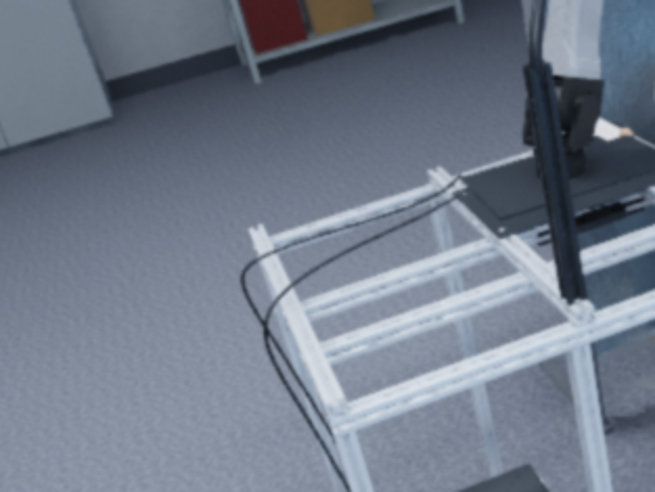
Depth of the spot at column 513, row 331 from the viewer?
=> 208 centimeters
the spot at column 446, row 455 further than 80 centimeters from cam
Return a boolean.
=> true
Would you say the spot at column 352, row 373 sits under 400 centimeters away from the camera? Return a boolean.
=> true
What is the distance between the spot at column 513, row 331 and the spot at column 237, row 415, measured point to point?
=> 62 centimeters
